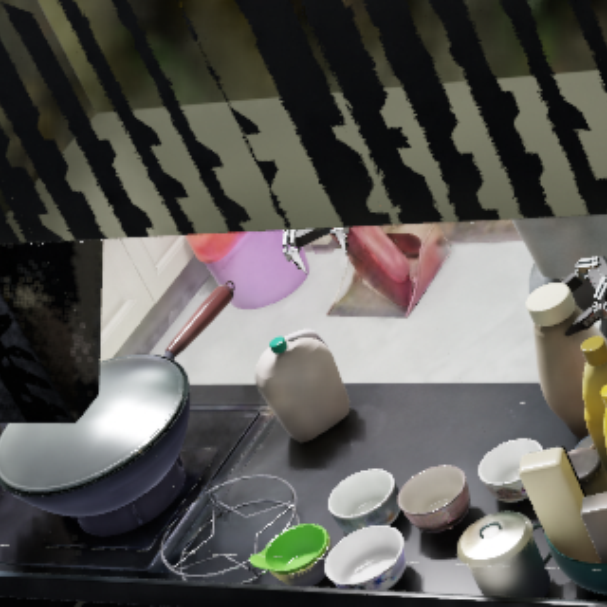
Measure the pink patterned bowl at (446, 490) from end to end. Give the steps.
Physical size: about 11.5 cm
Edge pixels: (411, 523), (462, 472)
Size in the image = sqrt((462 - 411)^2 + (523 - 472)^2) = 72 px
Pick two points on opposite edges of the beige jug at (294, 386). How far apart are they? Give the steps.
Physical size: about 13.4 cm
Edge pixels: (267, 404), (335, 362)
Size in the image = sqrt((335 - 267)^2 + (404 - 362)^2) = 80 px
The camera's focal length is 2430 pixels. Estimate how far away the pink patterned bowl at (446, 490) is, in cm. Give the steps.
Distance from the camera = focal length * physical size / size in the image = 2430 * 11.5 / 72 = 388.1 cm
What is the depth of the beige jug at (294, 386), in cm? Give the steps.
Distance from the camera = focal length * physical size / size in the image = 2430 * 13.4 / 80 = 407.0 cm
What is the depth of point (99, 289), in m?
3.71
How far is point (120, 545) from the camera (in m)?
4.03
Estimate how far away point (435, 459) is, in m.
3.92
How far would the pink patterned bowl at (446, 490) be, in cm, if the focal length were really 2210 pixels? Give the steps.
Distance from the camera = focal length * physical size / size in the image = 2210 * 11.5 / 72 = 353.0 cm
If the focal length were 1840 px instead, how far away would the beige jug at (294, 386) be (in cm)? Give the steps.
Distance from the camera = focal length * physical size / size in the image = 1840 * 13.4 / 80 = 308.2 cm
